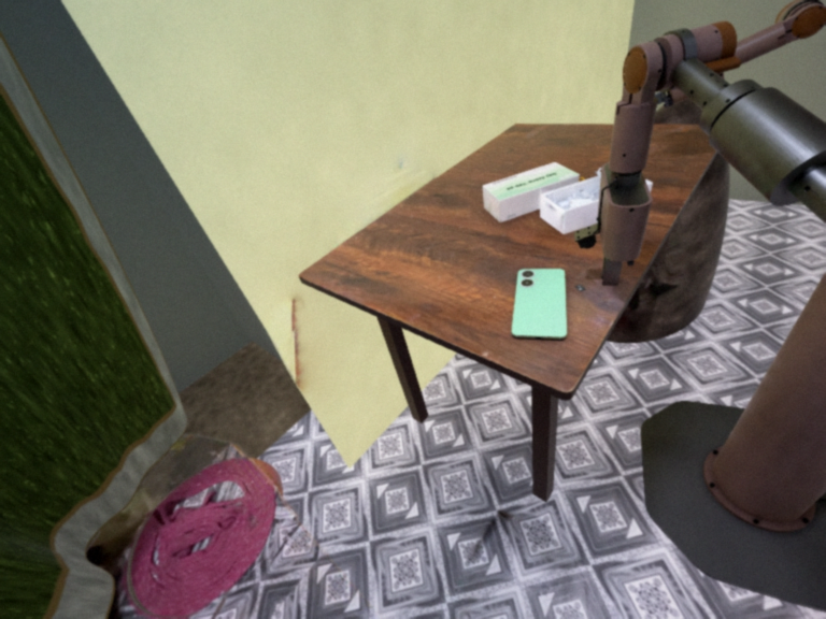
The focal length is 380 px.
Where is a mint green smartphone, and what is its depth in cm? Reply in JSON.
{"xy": [535, 320], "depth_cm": 57.6}
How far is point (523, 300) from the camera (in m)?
0.62
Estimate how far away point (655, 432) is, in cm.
109.3
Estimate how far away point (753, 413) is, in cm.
78.5
